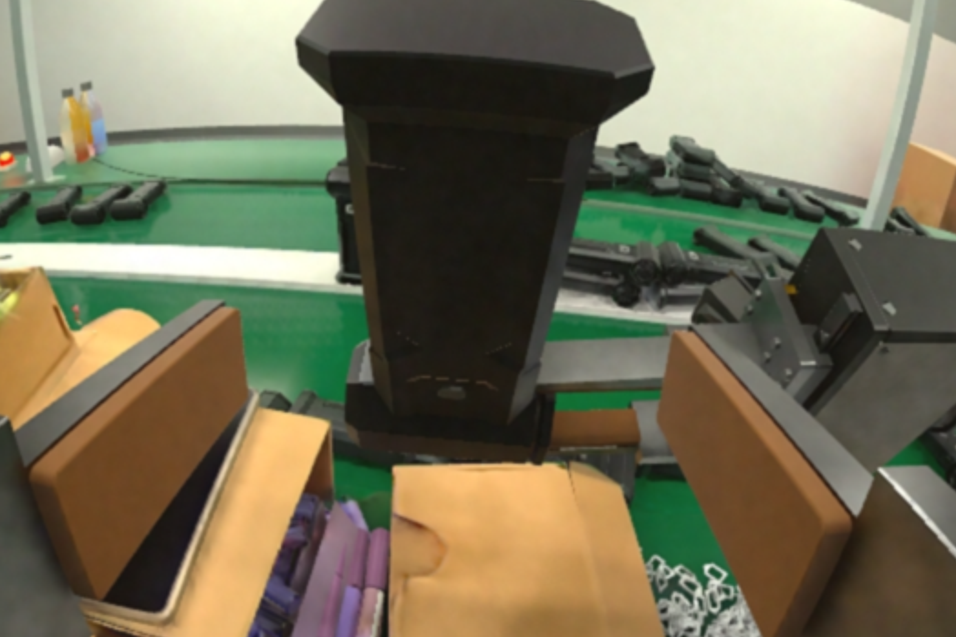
According to the camera on the gripper, do we move up or down to point at the open cardboard box seen at (263, 473)?
Down
right of the claw: the open cardboard box seen at (263, 473)? Return a boolean.
False
Must the jaws be moved left so they line up with the spot at (394, 422)? Return a boolean.
True
What forward distance along the gripper's axis separates the fingertips from the open cardboard box seen at (263, 473)?
18.1 centimetres
How big a vertical shift, in the gripper's frame, aims the gripper at the spot at (394, 422)?
5.8 centimetres down
